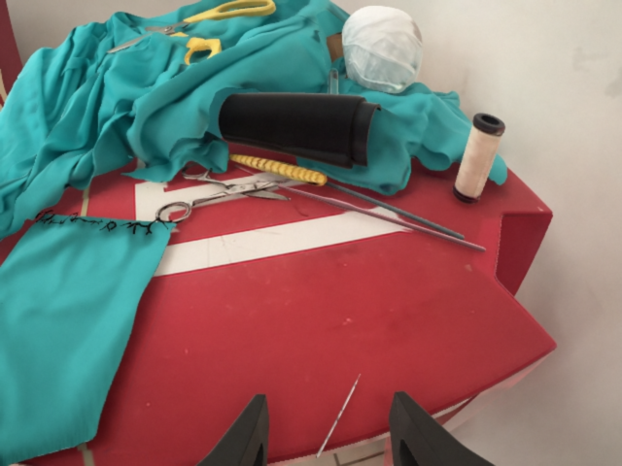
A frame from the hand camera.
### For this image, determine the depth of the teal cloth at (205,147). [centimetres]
21.7

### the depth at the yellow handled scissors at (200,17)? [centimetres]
26.6

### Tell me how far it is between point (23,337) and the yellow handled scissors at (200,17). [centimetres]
32.0

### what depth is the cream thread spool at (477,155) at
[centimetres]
16.8

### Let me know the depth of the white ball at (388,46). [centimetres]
24.4

